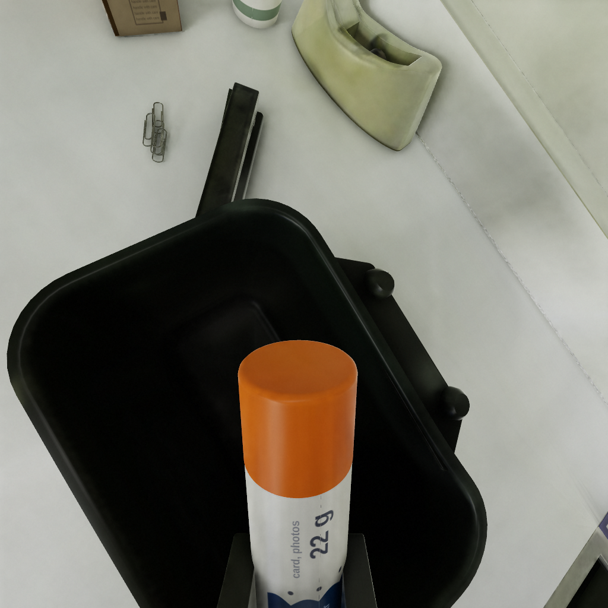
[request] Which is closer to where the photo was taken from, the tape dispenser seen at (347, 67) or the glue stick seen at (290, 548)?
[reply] The glue stick.
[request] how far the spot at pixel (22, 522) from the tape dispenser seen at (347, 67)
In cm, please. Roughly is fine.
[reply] ~49cm.
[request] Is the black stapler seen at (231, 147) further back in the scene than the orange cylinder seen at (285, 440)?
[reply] Yes.
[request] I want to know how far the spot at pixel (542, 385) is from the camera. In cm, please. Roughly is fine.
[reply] ~35cm.
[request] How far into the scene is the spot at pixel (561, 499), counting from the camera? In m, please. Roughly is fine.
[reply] ~0.34m.
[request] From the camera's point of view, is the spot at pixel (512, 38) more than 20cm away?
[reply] Yes.
